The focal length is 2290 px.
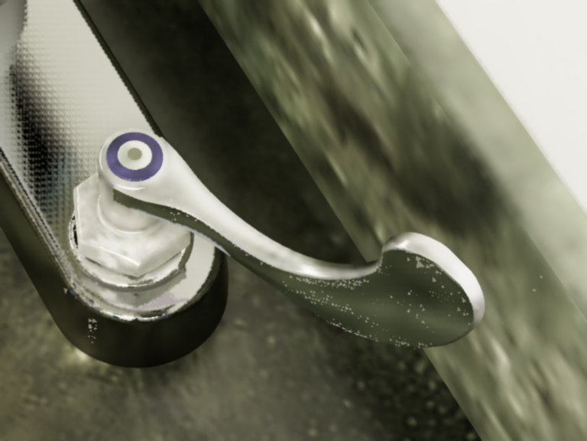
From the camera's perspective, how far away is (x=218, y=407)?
62.7 centimetres

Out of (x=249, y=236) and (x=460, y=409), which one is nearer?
(x=249, y=236)

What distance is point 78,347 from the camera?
632mm

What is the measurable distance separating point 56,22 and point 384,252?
0.531ft

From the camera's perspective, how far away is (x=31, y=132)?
63.7cm

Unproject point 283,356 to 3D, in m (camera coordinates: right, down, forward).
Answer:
(-0.003, 0.038, 0.636)

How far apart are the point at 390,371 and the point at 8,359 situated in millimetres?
105

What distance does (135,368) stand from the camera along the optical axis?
0.631m

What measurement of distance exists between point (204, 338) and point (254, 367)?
16 millimetres

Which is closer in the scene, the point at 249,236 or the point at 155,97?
the point at 249,236

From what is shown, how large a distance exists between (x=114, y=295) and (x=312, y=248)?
68 millimetres

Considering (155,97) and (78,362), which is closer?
(78,362)

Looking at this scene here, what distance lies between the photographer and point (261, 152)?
2.195 ft

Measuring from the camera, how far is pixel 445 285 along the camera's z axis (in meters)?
0.532

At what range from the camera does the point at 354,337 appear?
641 millimetres

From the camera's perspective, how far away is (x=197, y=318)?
24.51 inches

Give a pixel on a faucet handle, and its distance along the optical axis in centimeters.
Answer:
[424, 315], 54.7 centimeters

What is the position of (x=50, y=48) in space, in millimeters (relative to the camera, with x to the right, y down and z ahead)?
(-69, -49, 652)
